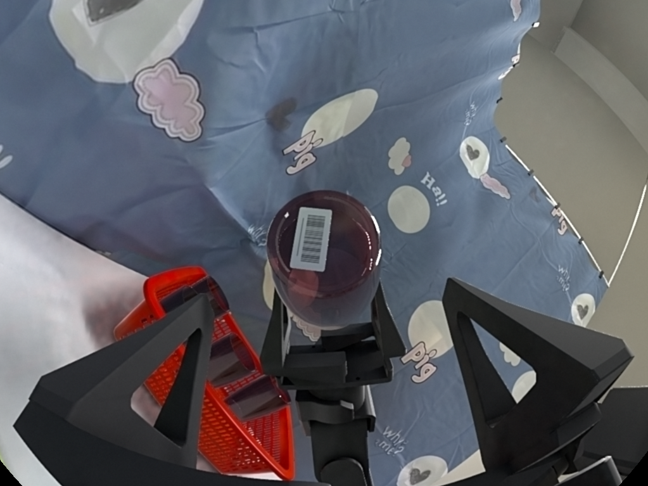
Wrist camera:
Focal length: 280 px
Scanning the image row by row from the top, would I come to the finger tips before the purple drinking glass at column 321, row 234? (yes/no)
No.

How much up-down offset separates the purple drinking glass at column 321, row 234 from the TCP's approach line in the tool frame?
Up 15 millimeters.

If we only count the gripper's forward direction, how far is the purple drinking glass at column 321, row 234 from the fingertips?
Approximately 29 millimeters.

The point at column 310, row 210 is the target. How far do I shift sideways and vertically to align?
Left 7 millimeters, up 22 millimeters.

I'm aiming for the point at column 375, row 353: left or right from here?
Right.

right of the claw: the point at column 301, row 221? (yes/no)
No.

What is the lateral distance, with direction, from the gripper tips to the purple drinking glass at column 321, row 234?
Left 2 millimeters.

